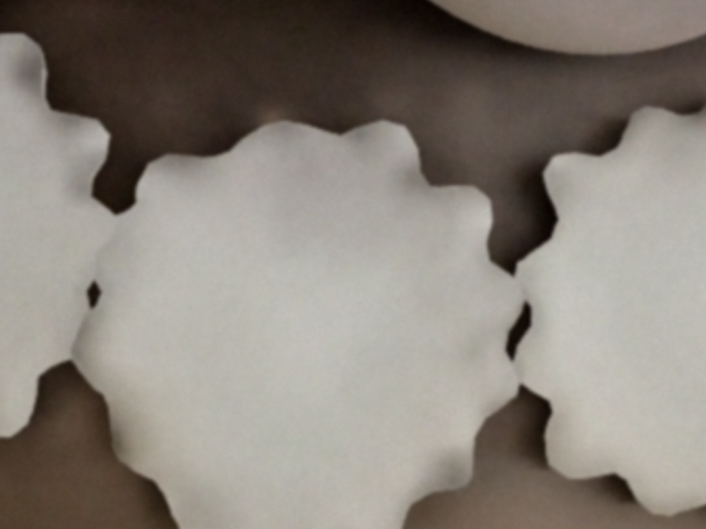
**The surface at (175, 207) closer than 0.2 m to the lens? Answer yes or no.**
Yes

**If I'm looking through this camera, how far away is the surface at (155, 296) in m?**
0.102

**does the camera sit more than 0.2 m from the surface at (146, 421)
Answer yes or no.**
No

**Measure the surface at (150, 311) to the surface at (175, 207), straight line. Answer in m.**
0.008

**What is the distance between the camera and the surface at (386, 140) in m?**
0.101

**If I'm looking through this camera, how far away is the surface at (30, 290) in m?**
0.103

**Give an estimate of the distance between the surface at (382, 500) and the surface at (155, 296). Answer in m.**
0.021

